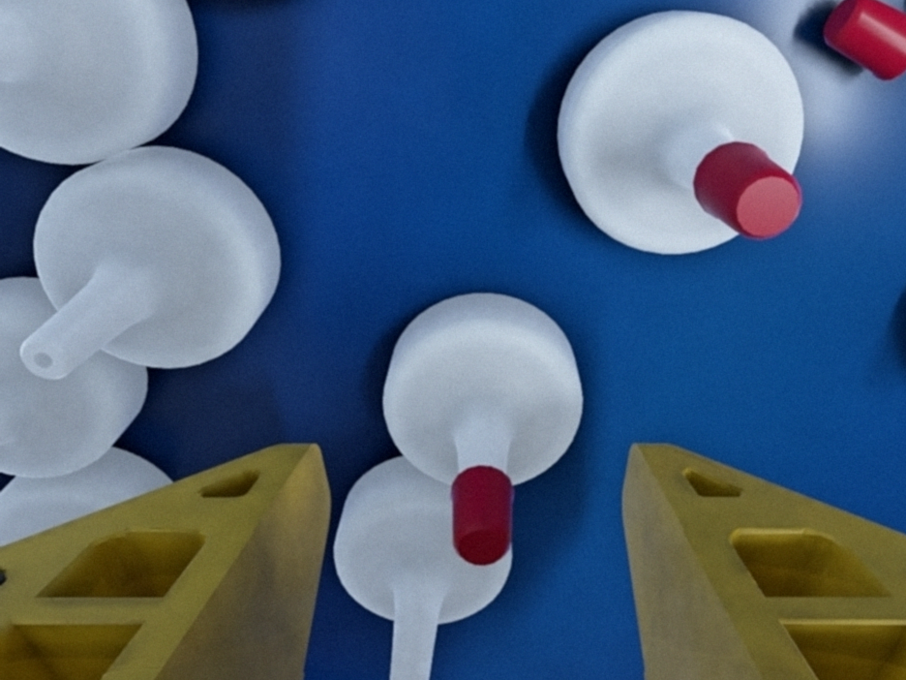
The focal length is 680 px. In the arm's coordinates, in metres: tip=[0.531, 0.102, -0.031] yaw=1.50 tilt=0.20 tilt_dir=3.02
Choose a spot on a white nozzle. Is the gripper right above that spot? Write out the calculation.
White nozzle: pixel (495, 350)
Where the gripper would land: (477, 402)
Error right in the picture: about 0.003 m
Error up in the picture: about 0.010 m
Picture right, in the arm's axes = (cos(yaw), sin(yaw)) = (cos(1.50), sin(1.50)) = (0.071, 0.997)
Picture up, in the arm's axes = (-sin(yaw), cos(yaw)) = (-0.997, 0.071)
Move = error right * picture right + error up * picture up = 0.003 * (0.071, 0.997) + 0.010 * (-0.997, 0.071) = (-0.010, 0.004) m
Goal = tip + move = (0.531, 0.102) + (-0.010, 0.004) = (0.521, 0.106) m
Distance to move = sqrt((-0.010)^2 + 0.004^2) = 0.011 m
Lined up (within 0.02 m)? 0.011 < 0.02, so yes
